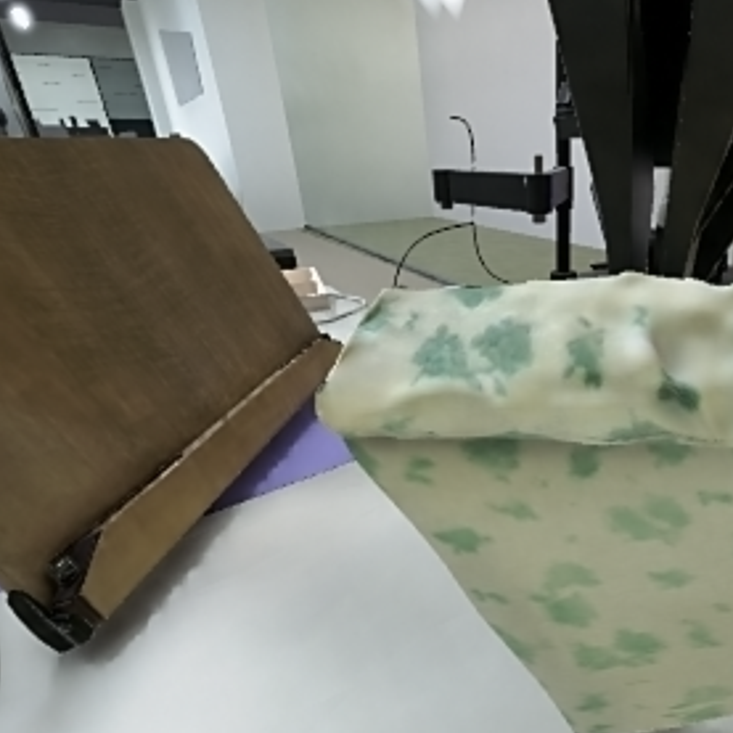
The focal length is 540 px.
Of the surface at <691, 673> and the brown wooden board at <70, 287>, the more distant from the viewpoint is the brown wooden board at <70, 287>.
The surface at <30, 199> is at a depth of 0.452 m.
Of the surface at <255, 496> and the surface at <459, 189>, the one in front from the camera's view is the surface at <255, 496>.
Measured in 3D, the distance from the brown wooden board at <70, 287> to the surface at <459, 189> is 0.512 m.
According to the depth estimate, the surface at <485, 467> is 0.127 m from the camera.
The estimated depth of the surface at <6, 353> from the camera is 0.393 m.
